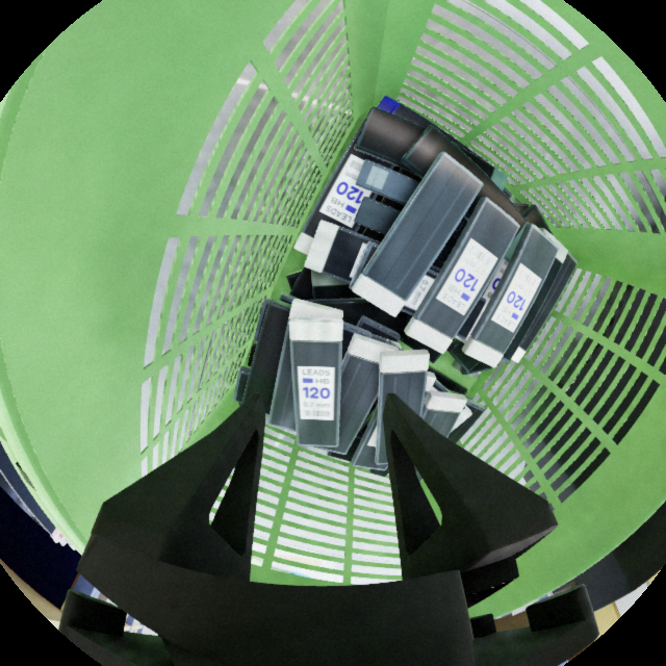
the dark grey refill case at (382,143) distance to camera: 14 centimeters
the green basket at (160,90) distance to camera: 3 centimeters
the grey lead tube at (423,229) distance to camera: 15 centimeters
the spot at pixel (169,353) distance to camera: 10 centimeters
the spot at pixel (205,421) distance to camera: 20 centimeters
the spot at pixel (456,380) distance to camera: 26 centimeters
